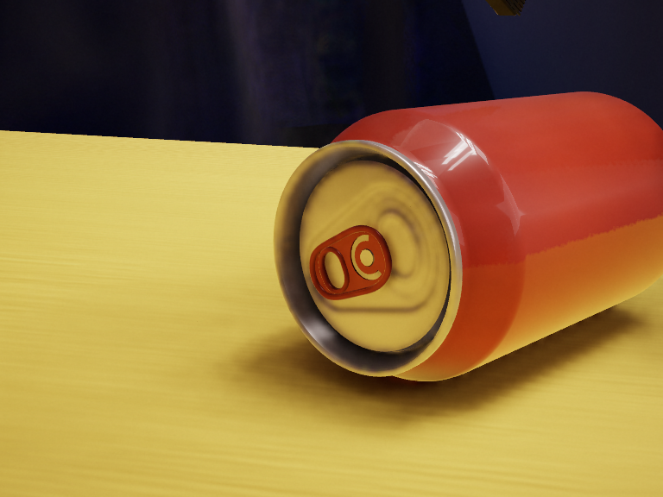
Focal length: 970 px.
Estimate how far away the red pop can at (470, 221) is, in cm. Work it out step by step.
Actual size ≈ 6.1 cm
Endpoints: (459, 103), (484, 364)
Apparent size = √((484 − 459)² + (364 − 103)²) = 262 px
Depth = focal length × actual size / apparent size = 970 × 6.1 / 262 = 22.6 cm
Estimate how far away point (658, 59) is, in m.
0.898
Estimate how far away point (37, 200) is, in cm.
42.7
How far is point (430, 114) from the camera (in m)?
0.222
